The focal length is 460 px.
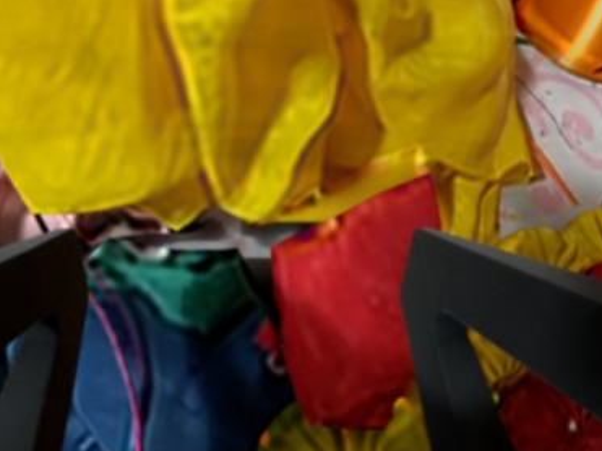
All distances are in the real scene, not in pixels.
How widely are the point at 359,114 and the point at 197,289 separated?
0.06m

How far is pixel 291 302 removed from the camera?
112 millimetres

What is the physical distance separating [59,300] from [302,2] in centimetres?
7.1

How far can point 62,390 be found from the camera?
2.30 inches

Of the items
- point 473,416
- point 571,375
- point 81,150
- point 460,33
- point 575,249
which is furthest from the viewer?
point 575,249

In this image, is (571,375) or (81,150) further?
(81,150)

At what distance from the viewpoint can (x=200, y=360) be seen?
0.10m

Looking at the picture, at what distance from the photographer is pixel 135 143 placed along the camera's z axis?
0.08 m

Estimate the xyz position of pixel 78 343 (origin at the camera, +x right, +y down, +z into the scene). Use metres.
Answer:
(-0.035, 0.019, 0.066)

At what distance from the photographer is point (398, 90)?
0.377ft

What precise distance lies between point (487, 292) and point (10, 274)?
55mm

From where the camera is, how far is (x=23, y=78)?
0.07 metres

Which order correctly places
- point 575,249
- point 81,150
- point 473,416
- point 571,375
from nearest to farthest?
1. point 571,375
2. point 473,416
3. point 81,150
4. point 575,249

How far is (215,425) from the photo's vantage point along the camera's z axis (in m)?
0.11

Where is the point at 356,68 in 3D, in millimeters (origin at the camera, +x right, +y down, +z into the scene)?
(14, -37, 105)

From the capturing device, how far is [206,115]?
8.7cm

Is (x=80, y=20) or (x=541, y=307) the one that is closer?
(x=541, y=307)

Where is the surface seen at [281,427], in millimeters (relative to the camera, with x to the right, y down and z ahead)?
(-4, 52, 112)

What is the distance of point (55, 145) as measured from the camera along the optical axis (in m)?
0.08

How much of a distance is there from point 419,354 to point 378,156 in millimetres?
65

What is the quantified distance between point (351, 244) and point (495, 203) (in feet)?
0.24

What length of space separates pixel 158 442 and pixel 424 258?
0.08 metres

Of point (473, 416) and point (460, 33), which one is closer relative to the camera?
point (473, 416)
